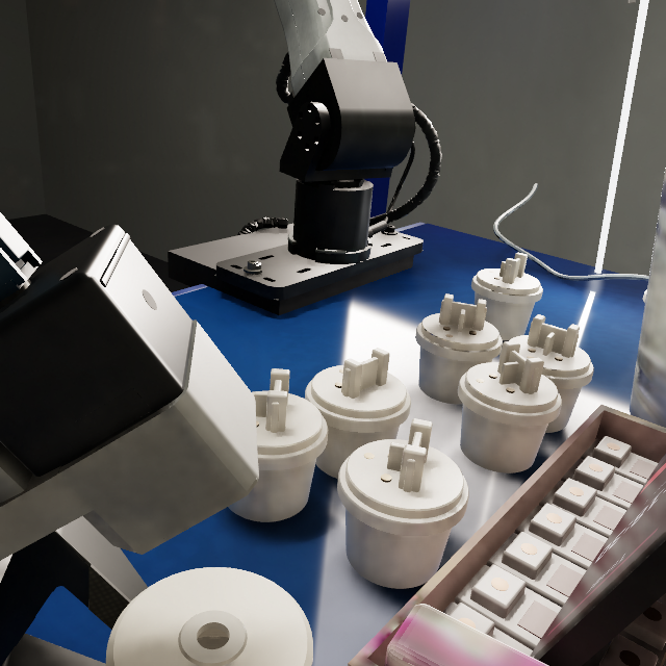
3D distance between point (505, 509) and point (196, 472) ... 17.1 centimeters.
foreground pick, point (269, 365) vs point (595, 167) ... Point (269, 365).
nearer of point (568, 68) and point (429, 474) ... Point (429, 474).
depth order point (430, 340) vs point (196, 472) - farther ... Point (430, 340).
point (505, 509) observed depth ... 24.9 centimeters.
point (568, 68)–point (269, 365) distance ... 146.1 centimeters.
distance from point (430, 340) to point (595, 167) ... 141.3 centimeters.
